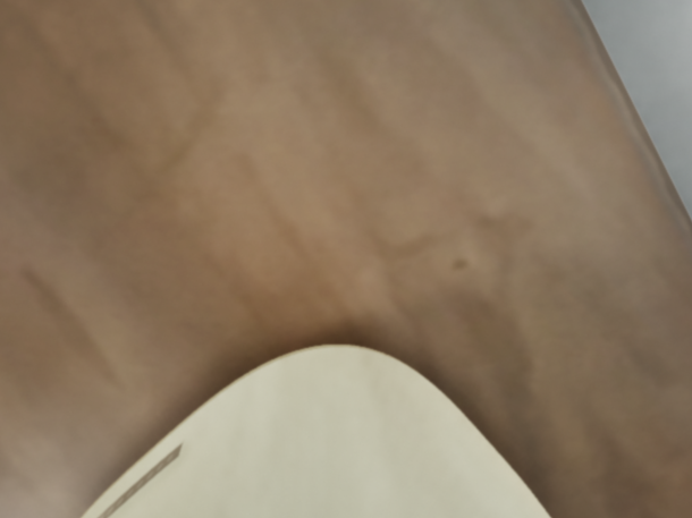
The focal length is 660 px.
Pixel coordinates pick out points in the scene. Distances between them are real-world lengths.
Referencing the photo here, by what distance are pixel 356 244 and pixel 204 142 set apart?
0.051 m

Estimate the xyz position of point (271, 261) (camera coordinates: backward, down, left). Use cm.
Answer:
(-18.8, 0.1, 2.1)

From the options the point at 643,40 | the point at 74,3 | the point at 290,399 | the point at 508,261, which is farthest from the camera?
the point at 643,40

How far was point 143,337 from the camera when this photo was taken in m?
0.186

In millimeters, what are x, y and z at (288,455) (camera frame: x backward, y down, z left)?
(-118, 35, 10)

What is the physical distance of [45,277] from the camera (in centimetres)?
18.0

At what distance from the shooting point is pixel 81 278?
181mm

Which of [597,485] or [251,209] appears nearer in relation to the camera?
[251,209]

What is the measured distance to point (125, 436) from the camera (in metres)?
0.188

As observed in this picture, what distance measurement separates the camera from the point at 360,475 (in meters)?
0.107

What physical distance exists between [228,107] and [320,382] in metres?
0.080

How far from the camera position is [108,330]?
0.184m

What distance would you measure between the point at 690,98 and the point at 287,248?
0.680 feet

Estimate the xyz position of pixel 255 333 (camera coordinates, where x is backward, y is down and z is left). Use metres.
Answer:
(-0.190, 0.021, 0.026)

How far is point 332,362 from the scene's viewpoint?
162 mm

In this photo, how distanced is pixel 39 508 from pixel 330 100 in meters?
0.141

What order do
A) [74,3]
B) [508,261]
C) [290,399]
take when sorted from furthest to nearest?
[508,261]
[74,3]
[290,399]

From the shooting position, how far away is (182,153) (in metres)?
0.181

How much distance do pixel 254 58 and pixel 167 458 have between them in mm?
105

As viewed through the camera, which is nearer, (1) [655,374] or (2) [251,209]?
(2) [251,209]

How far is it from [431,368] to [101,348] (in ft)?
0.311

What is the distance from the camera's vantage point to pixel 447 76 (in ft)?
0.617

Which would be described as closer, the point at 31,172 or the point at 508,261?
the point at 31,172
